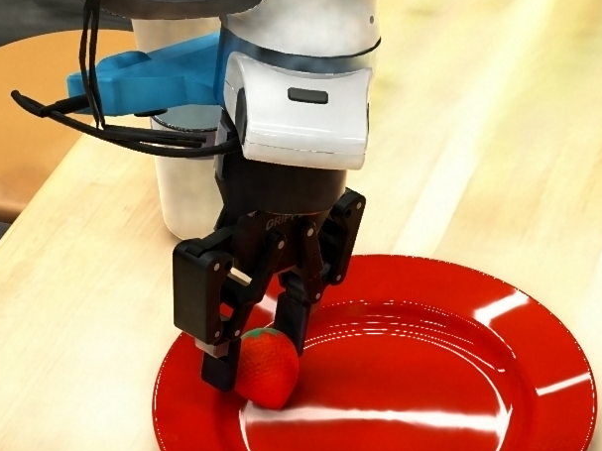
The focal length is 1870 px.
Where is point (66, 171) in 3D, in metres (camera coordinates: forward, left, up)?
(1.322, 0.166, 0.038)

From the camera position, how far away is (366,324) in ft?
3.832

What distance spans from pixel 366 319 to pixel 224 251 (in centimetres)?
16.6

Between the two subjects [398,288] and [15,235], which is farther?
[15,235]

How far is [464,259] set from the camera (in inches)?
48.17

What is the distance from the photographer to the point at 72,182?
1.311 m

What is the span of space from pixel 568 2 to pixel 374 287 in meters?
0.407

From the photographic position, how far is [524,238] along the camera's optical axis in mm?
1238

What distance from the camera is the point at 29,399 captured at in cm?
113.2

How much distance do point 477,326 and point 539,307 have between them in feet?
0.129

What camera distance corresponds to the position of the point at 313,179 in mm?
1016

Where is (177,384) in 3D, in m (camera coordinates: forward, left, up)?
(1.106, 0.074, -0.094)

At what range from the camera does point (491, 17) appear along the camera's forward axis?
57.70 inches

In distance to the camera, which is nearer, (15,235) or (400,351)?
(400,351)

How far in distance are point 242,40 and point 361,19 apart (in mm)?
63

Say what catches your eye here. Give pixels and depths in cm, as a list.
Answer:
- small toy strawberry [265,348]: 109.5 cm

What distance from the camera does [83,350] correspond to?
1.167 metres

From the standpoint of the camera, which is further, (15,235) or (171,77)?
(15,235)
